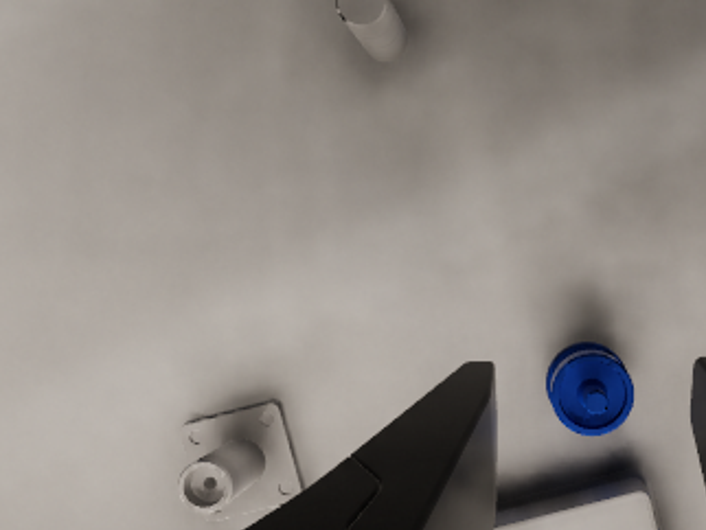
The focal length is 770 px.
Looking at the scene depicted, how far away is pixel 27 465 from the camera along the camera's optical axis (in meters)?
0.15

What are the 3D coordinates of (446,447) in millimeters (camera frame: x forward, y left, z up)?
(75, -9, -18)

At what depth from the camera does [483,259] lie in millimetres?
132

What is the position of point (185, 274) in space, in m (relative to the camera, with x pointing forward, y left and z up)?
(0.144, 0.027, -0.002)

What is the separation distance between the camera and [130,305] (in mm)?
146

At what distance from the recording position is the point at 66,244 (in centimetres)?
14.8

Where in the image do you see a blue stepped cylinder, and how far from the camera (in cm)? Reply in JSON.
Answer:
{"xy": [577, 397], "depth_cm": 11.5}

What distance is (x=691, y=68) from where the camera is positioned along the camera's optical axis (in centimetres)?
12.4

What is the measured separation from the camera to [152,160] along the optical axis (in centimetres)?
14.5

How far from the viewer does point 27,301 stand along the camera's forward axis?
0.15 m

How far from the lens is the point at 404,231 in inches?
5.32
